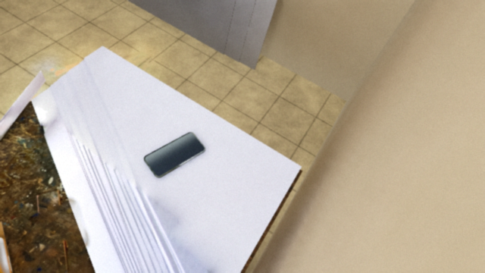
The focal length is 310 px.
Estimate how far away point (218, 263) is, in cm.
76.9
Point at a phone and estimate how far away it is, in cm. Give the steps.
Pixel: (185, 147)
Edges: (149, 168), (199, 139)
Size in pixels = sqrt((199 - 149)^2 + (168 - 139)^2) = 58 px
Real size: about 16.8 cm
Distance from the camera = focal length * real size / size in pixels = 310 * 16.8 / 58 = 89.8 cm
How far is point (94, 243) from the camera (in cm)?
76.9
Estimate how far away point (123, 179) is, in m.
0.85
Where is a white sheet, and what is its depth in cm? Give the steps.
Pixel: (103, 125)
Edges: (39, 123), (252, 252)
Size in pixels = sqrt((252 - 39)^2 + (252 - 123)^2) = 249 px
Real size: about 71.6 cm
Distance from the camera = focal length * real size / size in pixels = 310 * 71.6 / 249 = 89.1 cm
